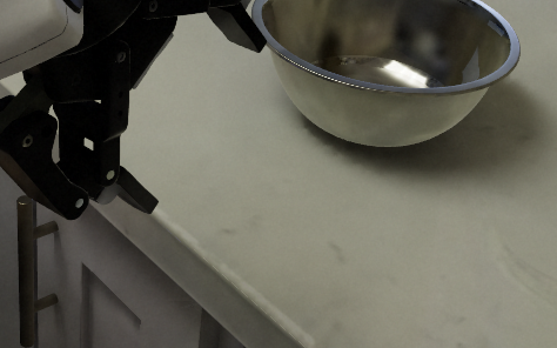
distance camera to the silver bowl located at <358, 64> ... 0.904 meters.
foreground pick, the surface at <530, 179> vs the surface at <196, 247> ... The surface at <196, 247>.
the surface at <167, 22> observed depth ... 0.469 meters.
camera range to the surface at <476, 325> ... 0.671 meters.
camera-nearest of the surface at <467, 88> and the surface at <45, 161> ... The surface at <45, 161>.
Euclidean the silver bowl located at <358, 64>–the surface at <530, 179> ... 0.178 meters.
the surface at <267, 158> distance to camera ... 0.795 meters.
